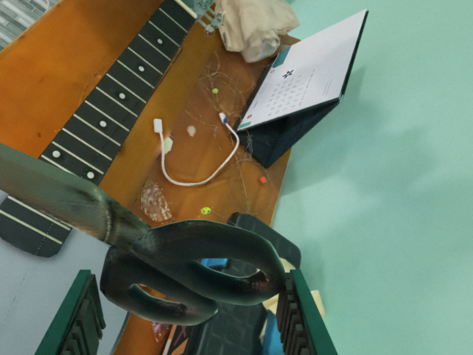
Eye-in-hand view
Compared with the fingertips, the white usb cable sits off to the side by 6.4 centimeters left.
Measured at the fingertips, my distance to the crumpled cellophane at (150, 201) is 33.2 centimeters.
In the pointing direction, the distance still to close between the jaws and the white usb cable is 38.2 centimeters.
